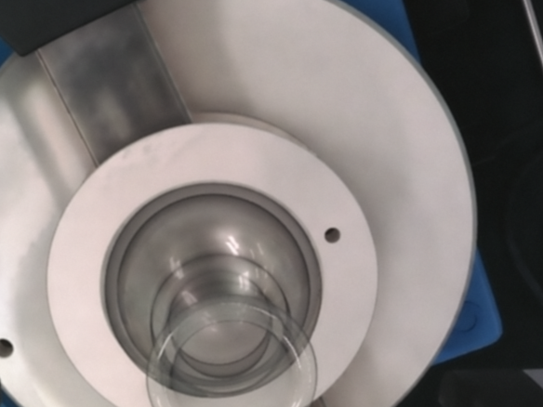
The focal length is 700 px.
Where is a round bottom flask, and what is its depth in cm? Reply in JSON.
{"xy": [244, 295], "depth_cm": 10.8}
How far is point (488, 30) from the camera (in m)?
0.261
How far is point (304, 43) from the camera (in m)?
0.173
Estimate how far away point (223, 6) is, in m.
0.171
